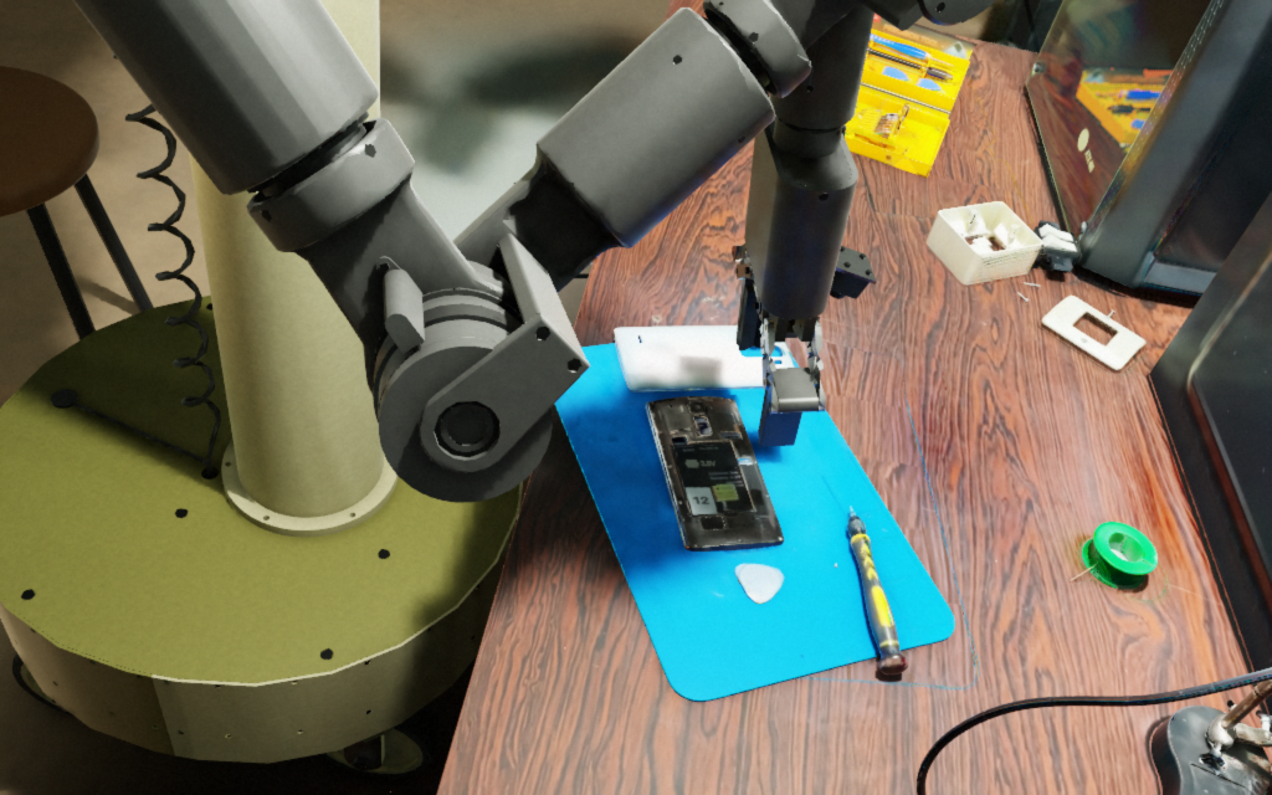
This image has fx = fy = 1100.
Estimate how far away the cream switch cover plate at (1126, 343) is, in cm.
93.1
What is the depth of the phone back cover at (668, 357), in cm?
87.8
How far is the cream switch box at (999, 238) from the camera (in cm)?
99.3
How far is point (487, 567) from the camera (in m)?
1.184
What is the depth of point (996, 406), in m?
0.884
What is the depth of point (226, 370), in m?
1.063
